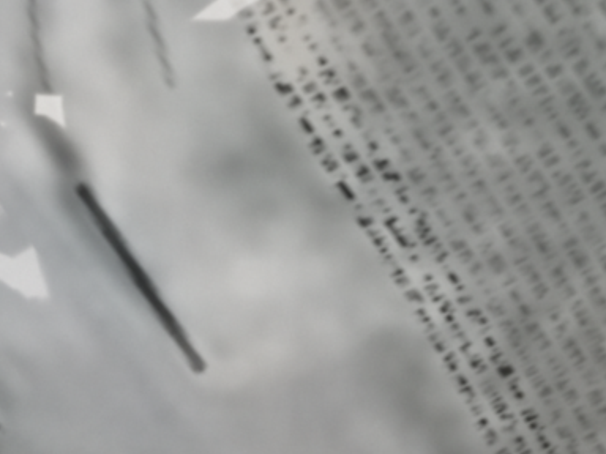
From the lens, pixel (423, 238) is about 0.11 m away.
Pixel (131, 416) is at a depth of 0.12 m.
A string stretched from pixel (347, 152) to pixel (289, 391) would measure 0.03 m.
From the look of it, pixel (289, 391) is 0.12 m from the camera.
From the look of it, pixel (347, 152) is 0.10 m from the camera.
